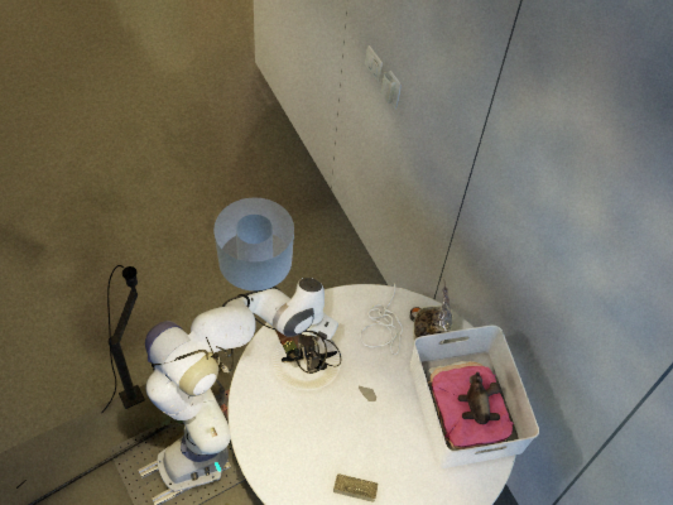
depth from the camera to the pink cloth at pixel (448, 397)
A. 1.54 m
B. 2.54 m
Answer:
B
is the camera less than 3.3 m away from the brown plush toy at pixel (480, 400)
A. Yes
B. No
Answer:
A
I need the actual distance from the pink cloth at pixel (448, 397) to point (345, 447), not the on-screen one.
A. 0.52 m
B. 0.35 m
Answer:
B
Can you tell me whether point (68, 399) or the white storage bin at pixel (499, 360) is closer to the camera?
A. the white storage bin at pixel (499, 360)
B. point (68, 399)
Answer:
A
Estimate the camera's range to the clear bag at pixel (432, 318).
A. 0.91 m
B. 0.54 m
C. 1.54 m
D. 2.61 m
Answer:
D
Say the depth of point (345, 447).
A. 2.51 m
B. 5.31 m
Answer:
A
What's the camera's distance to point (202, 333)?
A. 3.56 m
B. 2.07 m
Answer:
B
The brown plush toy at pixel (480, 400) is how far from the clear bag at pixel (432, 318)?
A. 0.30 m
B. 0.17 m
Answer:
A
